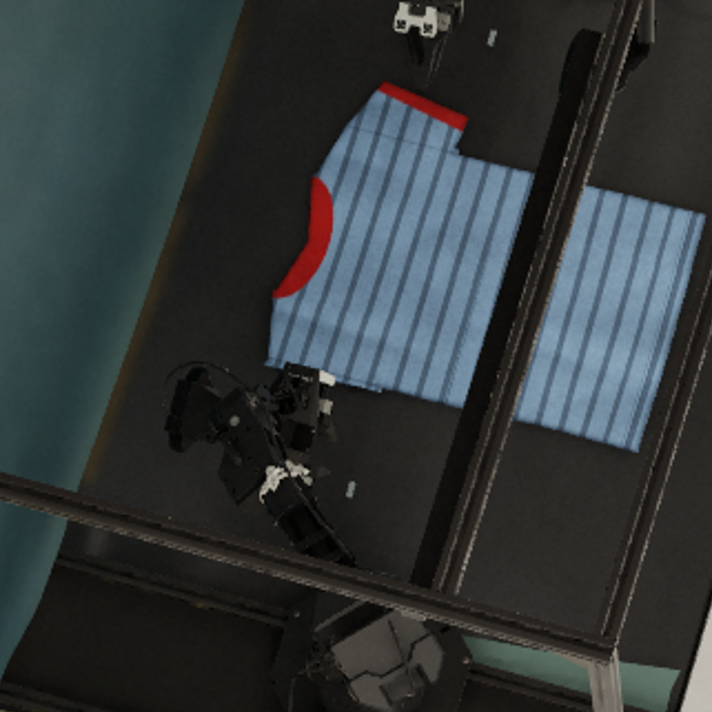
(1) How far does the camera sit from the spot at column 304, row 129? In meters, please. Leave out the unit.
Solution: 4.51
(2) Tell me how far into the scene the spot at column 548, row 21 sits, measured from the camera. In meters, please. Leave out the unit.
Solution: 4.52
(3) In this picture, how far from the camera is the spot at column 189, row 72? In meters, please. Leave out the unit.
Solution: 4.48
